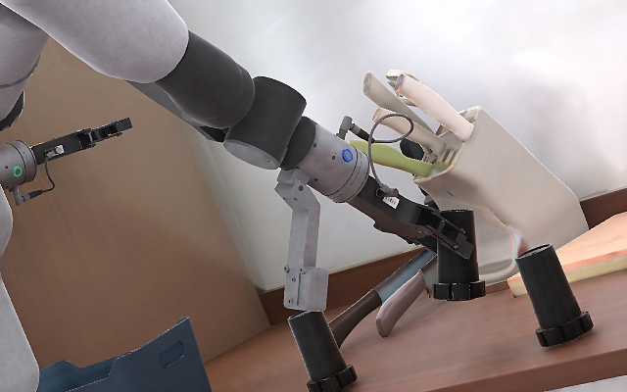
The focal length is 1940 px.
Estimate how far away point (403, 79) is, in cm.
229.3
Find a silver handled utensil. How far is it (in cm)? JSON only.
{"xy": [401, 303], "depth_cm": 240.9}
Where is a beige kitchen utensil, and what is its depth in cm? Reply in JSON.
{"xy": [435, 141], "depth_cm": 236.6}
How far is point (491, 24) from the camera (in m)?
2.511
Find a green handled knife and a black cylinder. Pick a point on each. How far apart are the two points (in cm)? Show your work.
Green handled knife: at (383, 159), depth ≈ 231.9 cm
Black cylinder: at (537, 269), depth ≈ 189.3 cm
Gap in the image plane ≈ 17.7 cm
Depth gap = 231.9 - 189.3 = 42.6 cm
Straight-line distance = √(gap in the image plane² + depth gap²) = √(17.7² + 42.6²) = 46.1 cm
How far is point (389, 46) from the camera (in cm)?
263.4
